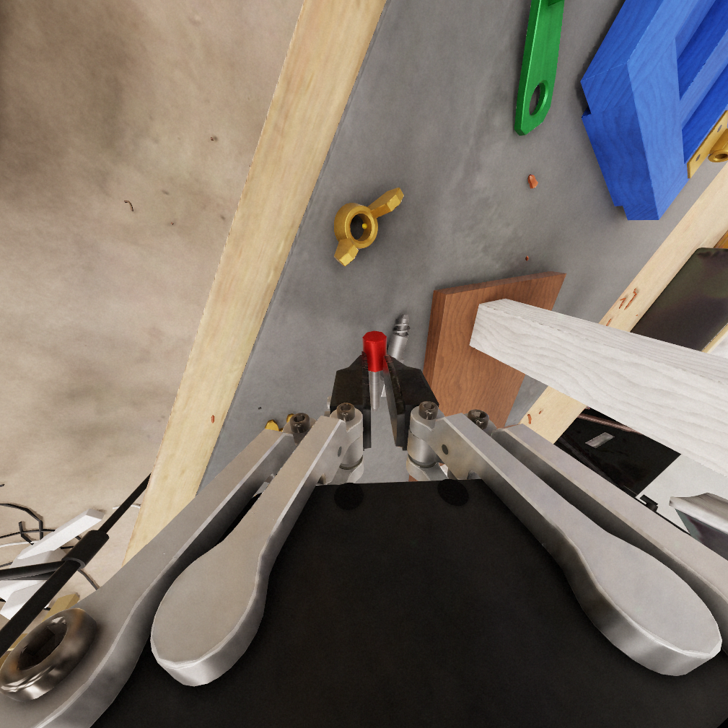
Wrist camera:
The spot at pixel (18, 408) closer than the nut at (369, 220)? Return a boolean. false
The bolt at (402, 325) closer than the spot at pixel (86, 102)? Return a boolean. true
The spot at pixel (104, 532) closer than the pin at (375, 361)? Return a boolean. false
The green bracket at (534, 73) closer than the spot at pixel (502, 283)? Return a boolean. true
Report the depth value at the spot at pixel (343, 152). about 4.5 inches
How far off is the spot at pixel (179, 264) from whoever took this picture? about 26.2 inches
